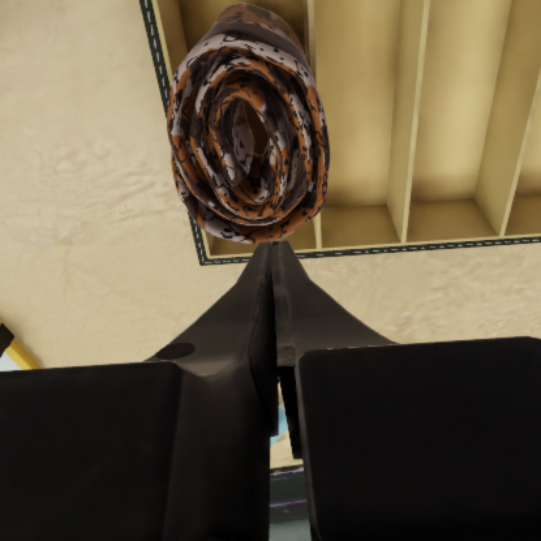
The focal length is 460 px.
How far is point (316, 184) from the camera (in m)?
0.219
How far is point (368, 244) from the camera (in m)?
0.272
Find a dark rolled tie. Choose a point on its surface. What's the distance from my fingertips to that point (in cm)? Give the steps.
Where the fingertips would meet: at (274, 235), depth ≈ 14.4 cm
Dark rolled tie: at (217, 134), depth ≈ 19.4 cm
Forward = object depth − fingertip depth = 19.4 − 14.4 = 5.0 cm
Right of the fingertips ≈ -2.6 cm
Down from the fingertips ≈ -3.9 cm
Total distance = √(forward² + right² + down²) = √(5.0² + (-2.6)² + (-3.9)²) = 6.9 cm
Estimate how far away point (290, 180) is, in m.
0.217
